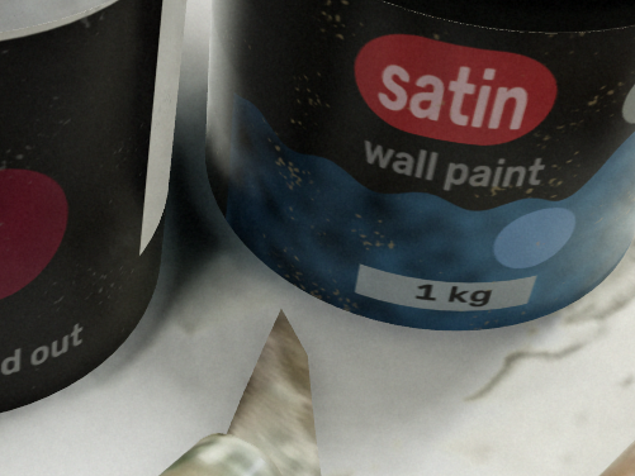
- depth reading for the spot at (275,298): 20.3 in.
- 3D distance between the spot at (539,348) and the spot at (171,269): 3.3 in.
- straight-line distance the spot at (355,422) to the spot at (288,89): 2.9 in.
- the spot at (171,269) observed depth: 20.4 in.
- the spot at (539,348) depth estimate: 20.2 in.
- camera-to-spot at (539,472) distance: 19.3 in.
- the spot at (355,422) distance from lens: 19.4 in.
